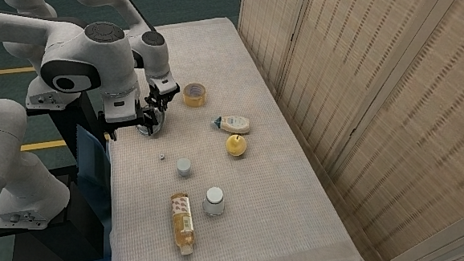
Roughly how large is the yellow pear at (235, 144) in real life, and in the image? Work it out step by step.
Real size ≈ 7.3 cm
Edges: (228, 151), (243, 138)
Size in pixels = √((243 − 228)² + (151 − 138)²) = 20 px
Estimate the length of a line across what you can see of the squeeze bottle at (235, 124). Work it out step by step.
Real size ≈ 12.4 cm
Edges: (218, 124), (249, 124)
Size in pixels = 249 − 218 = 31 px
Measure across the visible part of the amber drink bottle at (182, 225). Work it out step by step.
Real size ≈ 15.5 cm
Edges: (178, 193), (185, 244)
Size in pixels = √((185 − 178)² + (244 − 193)²) = 51 px
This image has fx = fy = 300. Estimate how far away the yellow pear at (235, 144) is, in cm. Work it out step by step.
Depth = focal length × real size ÷ size in pixels = 300 × 7.3 ÷ 20 = 109.5 cm
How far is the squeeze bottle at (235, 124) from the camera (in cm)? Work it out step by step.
Depth = focal length × real size ÷ size in pixels = 300 × 12.4 ÷ 31 = 120.0 cm
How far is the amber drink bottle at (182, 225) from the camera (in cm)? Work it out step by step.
Depth = focal length × real size ÷ size in pixels = 300 × 15.5 ÷ 51 = 91.2 cm
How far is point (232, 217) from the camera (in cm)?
98.8
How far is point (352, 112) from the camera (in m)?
1.053
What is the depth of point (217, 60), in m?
1.511
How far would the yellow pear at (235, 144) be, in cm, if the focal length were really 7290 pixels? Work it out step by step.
Depth = focal length × real size ÷ size in pixels = 7290 × 7.3 ÷ 20 = 2660.8 cm
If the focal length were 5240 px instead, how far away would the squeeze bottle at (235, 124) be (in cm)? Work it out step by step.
Depth = focal length × real size ÷ size in pixels = 5240 × 12.4 ÷ 31 = 2096.0 cm
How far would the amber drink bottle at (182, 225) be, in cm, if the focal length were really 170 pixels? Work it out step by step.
Depth = focal length × real size ÷ size in pixels = 170 × 15.5 ÷ 51 = 51.7 cm
